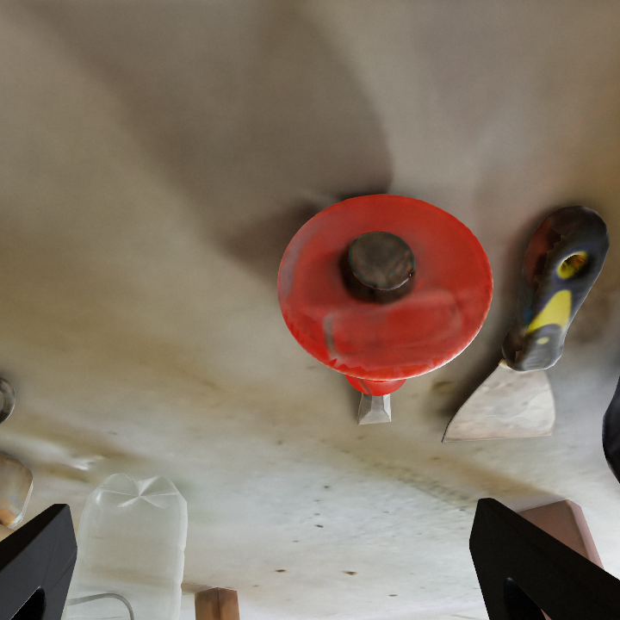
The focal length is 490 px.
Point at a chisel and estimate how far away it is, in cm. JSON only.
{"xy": [427, 289], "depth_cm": 17.4}
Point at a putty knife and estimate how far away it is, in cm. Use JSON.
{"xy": [575, 234], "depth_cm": 20.0}
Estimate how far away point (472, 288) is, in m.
0.172
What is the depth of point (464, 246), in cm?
18.0
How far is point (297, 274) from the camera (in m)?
0.184
